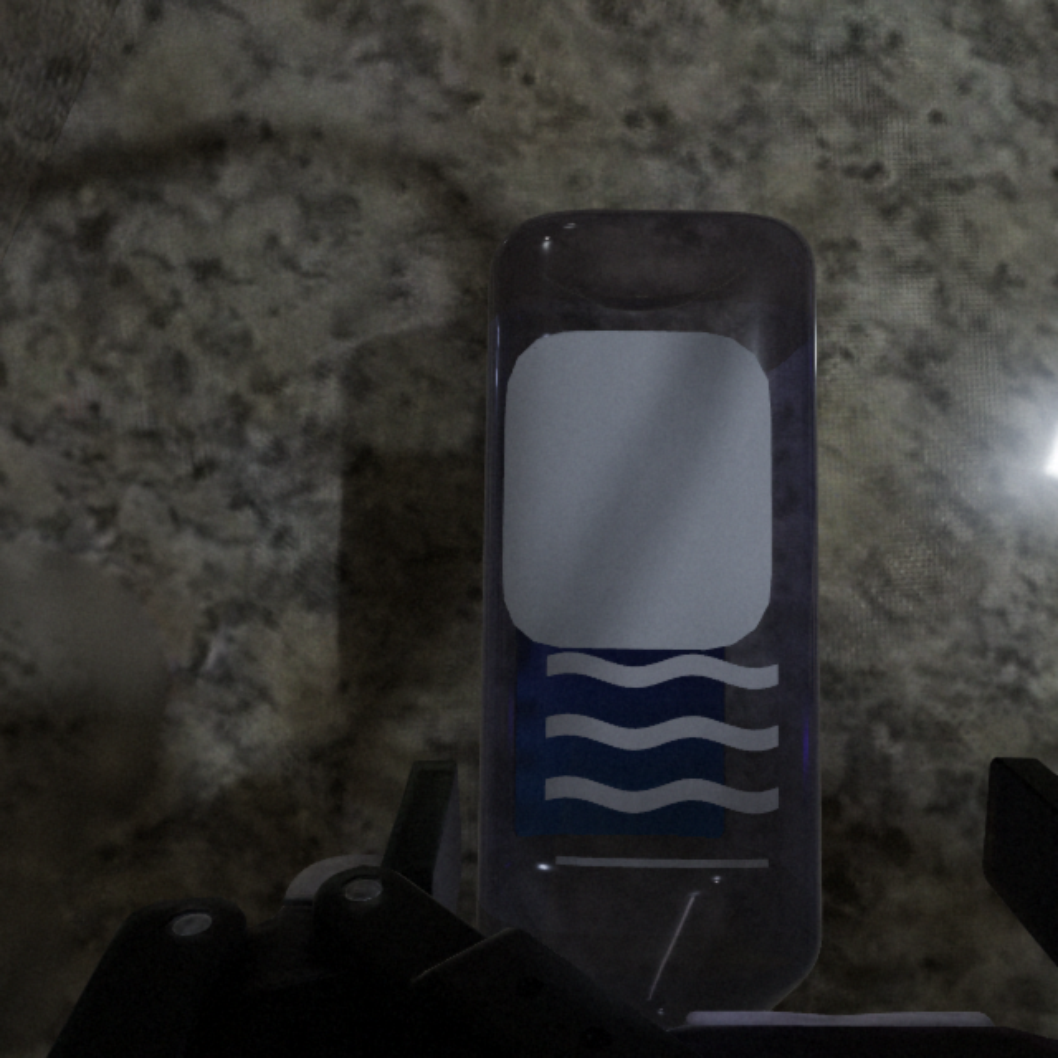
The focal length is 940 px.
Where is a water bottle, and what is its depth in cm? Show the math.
Pixel: (602, 786)
Opposite edges: (482, 619), (819, 619)
Size in pixels = 819 − 482 = 337 px
True size ≈ 5.8 cm
Depth = focal length × true size / size in pixels = 940 × 5.8 / 337 = 16.2 cm
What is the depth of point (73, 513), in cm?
21.8
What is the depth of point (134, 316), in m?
0.221
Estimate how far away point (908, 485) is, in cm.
21.9
